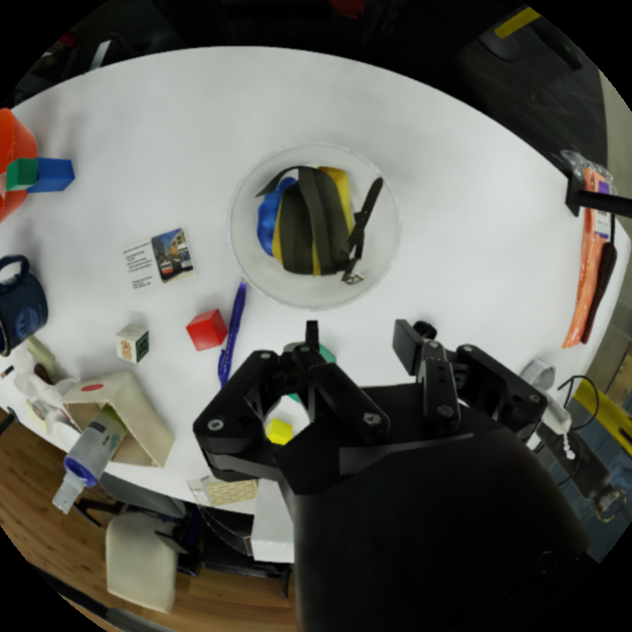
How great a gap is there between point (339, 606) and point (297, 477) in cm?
4.0

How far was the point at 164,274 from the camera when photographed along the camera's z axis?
0.781 feet

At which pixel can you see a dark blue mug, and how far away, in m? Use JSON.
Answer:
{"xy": [27, 303], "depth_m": 0.194}

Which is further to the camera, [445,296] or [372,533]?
[445,296]

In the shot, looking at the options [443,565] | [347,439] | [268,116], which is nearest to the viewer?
[443,565]

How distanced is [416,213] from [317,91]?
0.506 ft

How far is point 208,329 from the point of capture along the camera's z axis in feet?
0.767

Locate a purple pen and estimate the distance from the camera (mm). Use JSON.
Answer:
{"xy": [230, 347], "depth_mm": 264}

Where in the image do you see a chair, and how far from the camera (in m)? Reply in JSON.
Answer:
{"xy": [139, 549], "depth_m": 0.710}

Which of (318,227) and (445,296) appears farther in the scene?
(445,296)

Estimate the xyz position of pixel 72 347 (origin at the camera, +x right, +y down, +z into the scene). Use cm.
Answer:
(-36.2, 4.6, 26.6)

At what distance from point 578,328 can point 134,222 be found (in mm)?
678

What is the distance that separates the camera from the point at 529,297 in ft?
0.895

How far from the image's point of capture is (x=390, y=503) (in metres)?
0.033

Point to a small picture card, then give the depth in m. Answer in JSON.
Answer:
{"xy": [172, 257], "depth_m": 0.232}

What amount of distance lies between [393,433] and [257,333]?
216 mm

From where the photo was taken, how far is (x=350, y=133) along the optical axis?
19.8 cm

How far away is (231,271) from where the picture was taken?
0.244 meters

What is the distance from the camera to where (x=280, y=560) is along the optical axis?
26.5cm

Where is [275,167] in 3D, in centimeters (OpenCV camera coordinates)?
(-2.7, -10.2, 15.6)

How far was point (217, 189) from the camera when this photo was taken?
0.212 m
